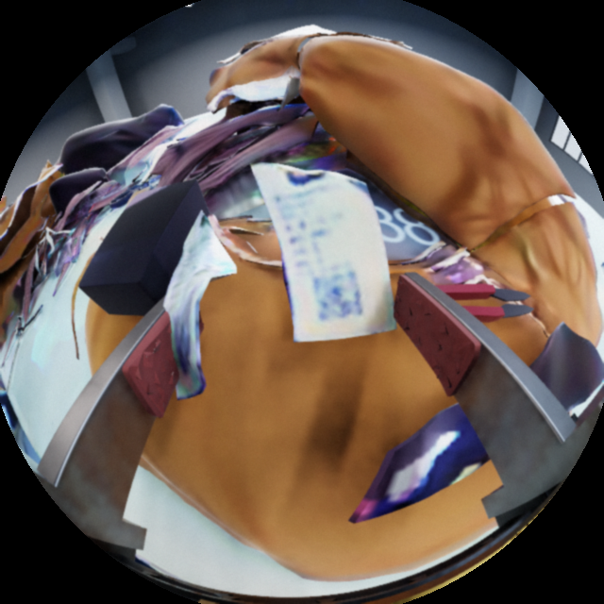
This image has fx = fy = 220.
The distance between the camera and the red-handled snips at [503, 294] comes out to 3.5 inches.
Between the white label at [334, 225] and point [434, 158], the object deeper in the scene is point [434, 158].
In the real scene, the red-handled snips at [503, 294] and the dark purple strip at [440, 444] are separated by 3.8 inches, point to point.
